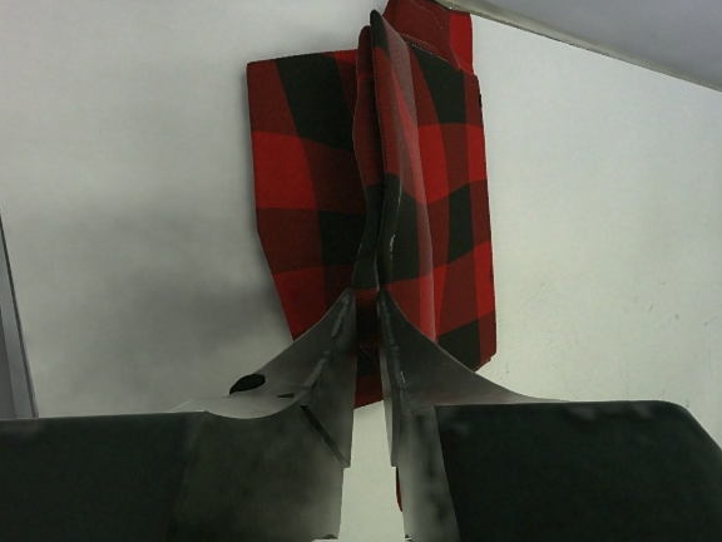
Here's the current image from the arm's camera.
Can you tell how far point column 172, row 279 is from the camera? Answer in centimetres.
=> Depth: 17.9 centimetres.
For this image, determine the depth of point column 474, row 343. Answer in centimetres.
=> Somewhere near 23.4 centimetres.
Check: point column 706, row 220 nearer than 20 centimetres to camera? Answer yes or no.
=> No
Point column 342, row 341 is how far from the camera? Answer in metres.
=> Close to 0.095 metres.
